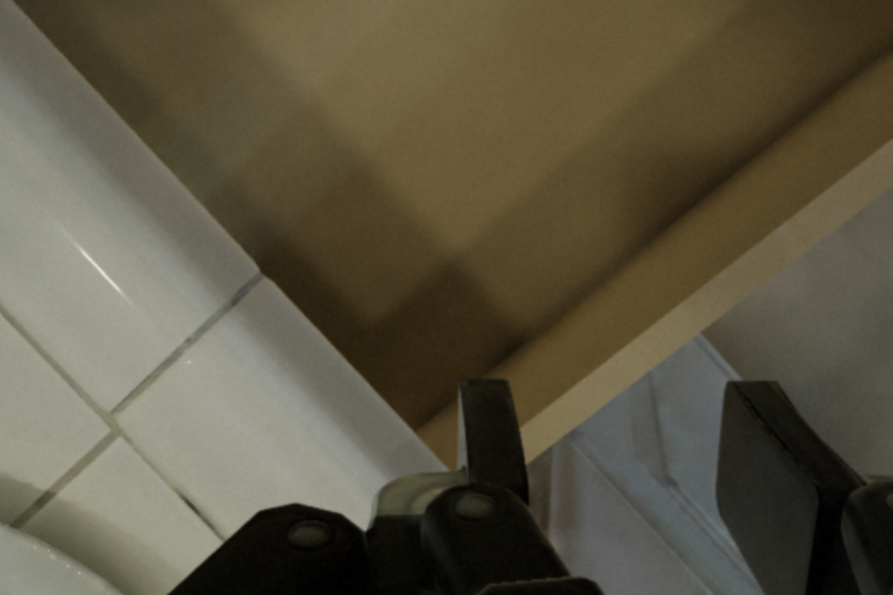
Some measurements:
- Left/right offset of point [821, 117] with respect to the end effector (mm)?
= 120 right
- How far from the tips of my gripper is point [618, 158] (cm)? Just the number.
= 28.4
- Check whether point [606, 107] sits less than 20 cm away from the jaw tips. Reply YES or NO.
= NO
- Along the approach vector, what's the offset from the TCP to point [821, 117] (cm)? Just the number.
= 24.9
